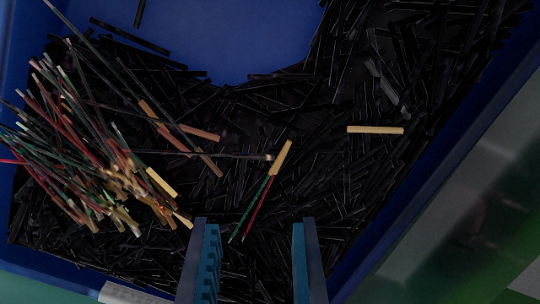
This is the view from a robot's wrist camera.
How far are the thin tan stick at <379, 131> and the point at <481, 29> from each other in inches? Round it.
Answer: 2
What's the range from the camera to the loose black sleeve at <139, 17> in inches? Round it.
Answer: 5
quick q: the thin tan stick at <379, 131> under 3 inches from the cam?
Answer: nope
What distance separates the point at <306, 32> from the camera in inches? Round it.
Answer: 5
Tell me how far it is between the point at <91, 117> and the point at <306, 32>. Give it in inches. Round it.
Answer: 3
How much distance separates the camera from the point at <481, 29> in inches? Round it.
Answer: 5
